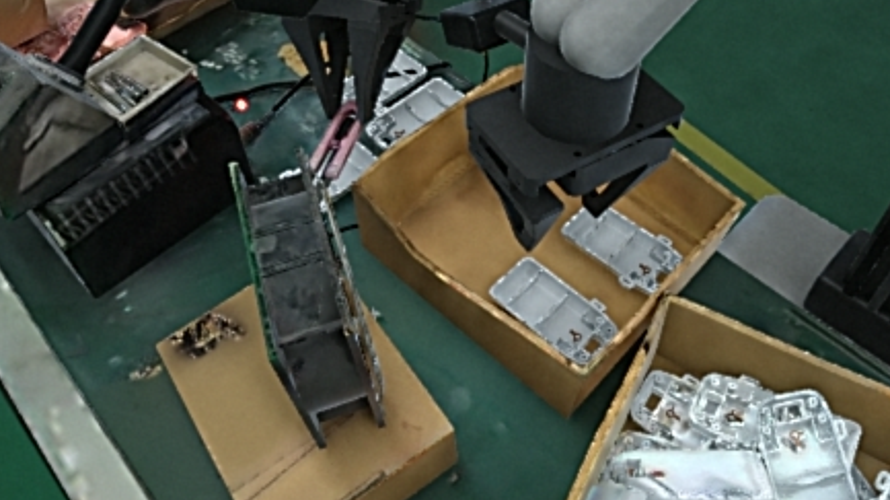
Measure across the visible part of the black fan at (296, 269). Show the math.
True size ≈ 13.8 cm
Endpoints: (270, 181), (339, 415)
Size in the image = √((339 − 270)² + (415 − 181)²) = 244 px
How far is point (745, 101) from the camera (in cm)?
171.8
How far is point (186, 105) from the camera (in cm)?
56.8
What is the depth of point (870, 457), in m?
0.474
